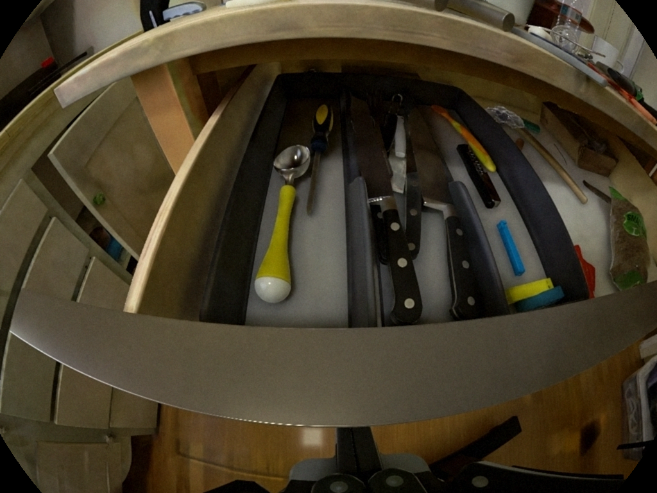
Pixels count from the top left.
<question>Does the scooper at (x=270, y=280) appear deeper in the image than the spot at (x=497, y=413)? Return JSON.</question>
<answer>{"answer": false}</answer>
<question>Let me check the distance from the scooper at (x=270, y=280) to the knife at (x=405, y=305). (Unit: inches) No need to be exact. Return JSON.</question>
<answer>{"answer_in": 4}</answer>
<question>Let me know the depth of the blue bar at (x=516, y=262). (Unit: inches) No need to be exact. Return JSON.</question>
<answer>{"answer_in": 8}</answer>
